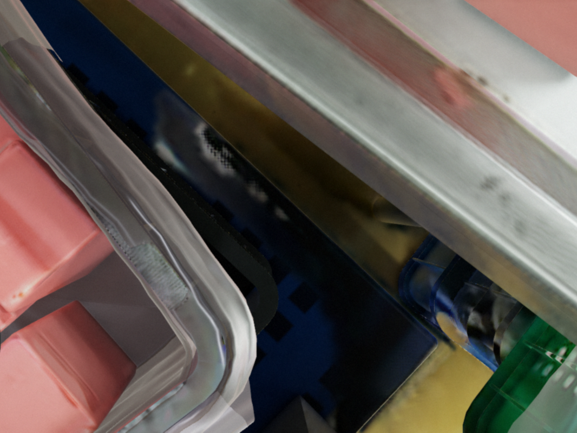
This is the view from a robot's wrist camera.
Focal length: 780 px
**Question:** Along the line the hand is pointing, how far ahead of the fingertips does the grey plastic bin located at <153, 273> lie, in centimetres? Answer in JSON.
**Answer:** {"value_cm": 34.9}

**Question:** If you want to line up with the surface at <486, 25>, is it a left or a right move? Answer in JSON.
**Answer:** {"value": "right"}

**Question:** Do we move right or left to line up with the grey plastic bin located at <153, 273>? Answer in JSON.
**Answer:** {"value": "left"}

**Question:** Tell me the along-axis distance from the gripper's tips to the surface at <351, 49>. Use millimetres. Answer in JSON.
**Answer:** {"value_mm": 209}

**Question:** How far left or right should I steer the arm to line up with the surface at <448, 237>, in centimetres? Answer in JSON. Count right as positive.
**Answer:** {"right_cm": 8.0}

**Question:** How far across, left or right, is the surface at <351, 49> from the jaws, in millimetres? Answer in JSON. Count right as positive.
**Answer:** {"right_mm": 28}

